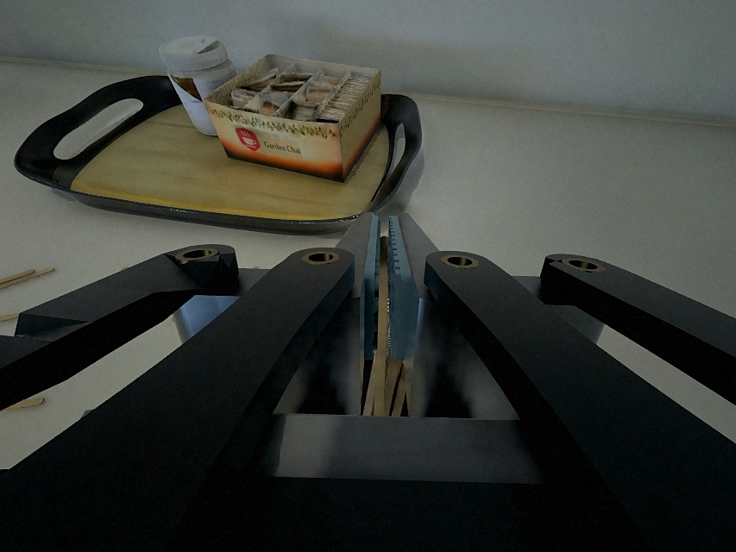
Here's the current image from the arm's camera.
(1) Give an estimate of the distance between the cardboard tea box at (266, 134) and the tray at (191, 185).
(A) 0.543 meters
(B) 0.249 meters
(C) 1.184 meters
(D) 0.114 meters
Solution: (D)
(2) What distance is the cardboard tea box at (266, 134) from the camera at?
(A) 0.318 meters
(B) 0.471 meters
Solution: (A)
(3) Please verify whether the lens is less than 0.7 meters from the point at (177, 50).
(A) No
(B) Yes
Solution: (B)
